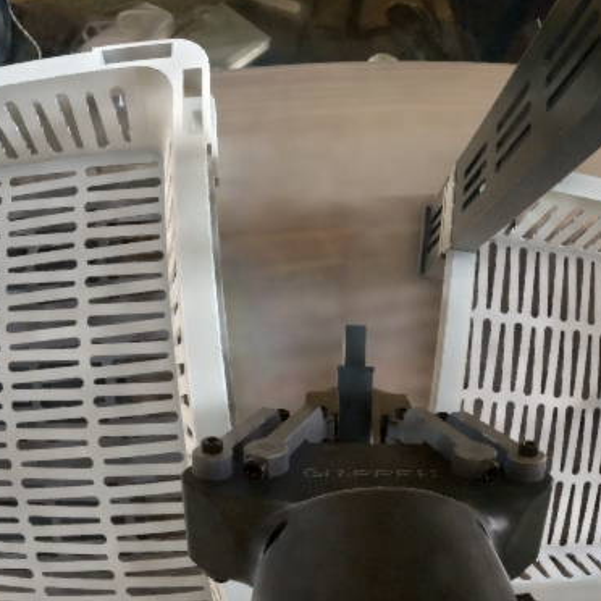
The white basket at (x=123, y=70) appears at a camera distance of 244 mm.
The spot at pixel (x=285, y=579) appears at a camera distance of 70 mm.
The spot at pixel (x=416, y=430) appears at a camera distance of 145 mm.
